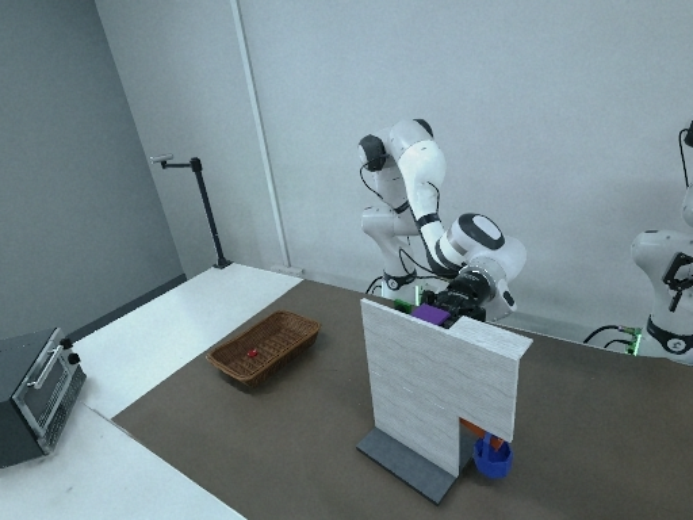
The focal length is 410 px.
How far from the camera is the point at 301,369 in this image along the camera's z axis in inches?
44.88

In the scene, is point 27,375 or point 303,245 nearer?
point 27,375

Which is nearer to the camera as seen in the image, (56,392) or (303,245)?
(56,392)

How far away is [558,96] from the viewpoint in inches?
55.29

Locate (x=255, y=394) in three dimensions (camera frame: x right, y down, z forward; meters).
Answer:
(-0.237, 0.349, 1.070)

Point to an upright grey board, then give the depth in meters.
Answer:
(421,355), 0.715 meters

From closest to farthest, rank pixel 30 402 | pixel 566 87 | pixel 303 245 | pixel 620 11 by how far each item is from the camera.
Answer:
pixel 30 402 → pixel 620 11 → pixel 566 87 → pixel 303 245

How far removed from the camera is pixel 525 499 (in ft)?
2.45

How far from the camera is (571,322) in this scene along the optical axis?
1.72 metres

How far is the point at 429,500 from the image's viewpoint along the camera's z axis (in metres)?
0.76

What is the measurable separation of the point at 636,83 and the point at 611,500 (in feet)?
3.92

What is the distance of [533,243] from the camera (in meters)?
1.66

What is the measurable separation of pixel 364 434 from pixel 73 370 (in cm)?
83.6

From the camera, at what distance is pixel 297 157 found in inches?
85.94

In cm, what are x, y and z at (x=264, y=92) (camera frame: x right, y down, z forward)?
(-42.1, -85.9, 212.0)

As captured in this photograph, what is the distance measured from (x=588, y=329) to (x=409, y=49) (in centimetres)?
133.9

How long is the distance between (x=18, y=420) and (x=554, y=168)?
1.74m

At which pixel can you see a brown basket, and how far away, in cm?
(290, 329), 129.3 cm

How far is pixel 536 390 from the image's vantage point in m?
0.97
